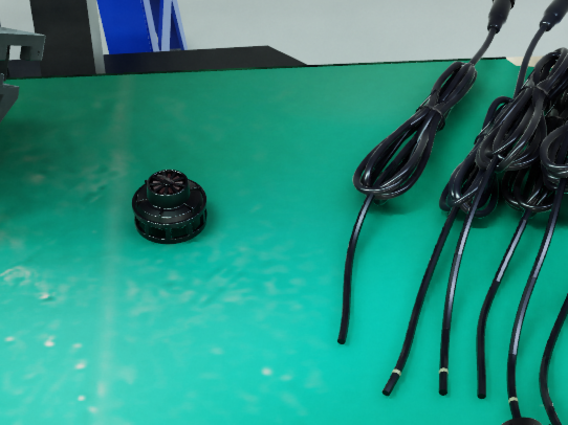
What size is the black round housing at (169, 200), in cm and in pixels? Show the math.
Real size ~ 3.9 cm
Edge pixels: (169, 169), (169, 243)
Apparent size = 243 - 169 = 74 px
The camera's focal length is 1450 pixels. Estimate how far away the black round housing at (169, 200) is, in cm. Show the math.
Depth = focal length * real size / apparent size = 1450 * 3.9 / 74 = 76.4 cm
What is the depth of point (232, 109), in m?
0.837
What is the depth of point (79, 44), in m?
1.309
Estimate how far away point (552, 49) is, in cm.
213.9
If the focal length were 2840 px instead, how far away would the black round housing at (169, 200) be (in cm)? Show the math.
Depth = focal length * real size / apparent size = 2840 * 3.9 / 74 = 149.7 cm
